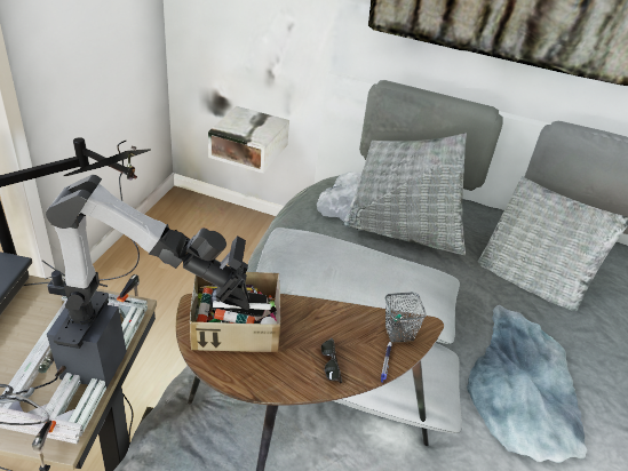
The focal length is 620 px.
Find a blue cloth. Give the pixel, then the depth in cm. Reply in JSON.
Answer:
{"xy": [522, 412], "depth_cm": 210.1}

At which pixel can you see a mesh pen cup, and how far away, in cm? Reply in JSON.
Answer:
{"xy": [396, 336], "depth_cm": 168.3}

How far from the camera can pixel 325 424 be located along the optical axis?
2043 millimetres

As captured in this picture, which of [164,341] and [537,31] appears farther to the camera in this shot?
[164,341]

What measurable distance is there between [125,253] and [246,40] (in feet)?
4.209

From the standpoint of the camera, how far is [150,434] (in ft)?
6.548

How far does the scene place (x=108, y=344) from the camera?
1719 millimetres

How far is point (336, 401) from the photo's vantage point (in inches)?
80.09

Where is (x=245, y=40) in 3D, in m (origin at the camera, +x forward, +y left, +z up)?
(3.180, 0.346, 0.984)

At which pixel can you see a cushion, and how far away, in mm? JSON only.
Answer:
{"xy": [415, 196], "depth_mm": 2611}

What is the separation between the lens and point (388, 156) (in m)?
2.740

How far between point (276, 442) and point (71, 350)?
702 millimetres

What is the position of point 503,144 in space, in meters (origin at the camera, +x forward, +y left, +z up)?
(2.930, -0.890, 0.426)

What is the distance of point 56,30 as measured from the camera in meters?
2.545

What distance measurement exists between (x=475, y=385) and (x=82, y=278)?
54.32 inches

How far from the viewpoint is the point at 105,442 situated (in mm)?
1964

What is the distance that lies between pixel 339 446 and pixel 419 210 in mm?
1059

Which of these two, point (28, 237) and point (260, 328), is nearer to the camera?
point (260, 328)

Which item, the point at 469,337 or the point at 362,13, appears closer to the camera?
the point at 469,337

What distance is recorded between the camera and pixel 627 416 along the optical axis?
219.9 centimetres
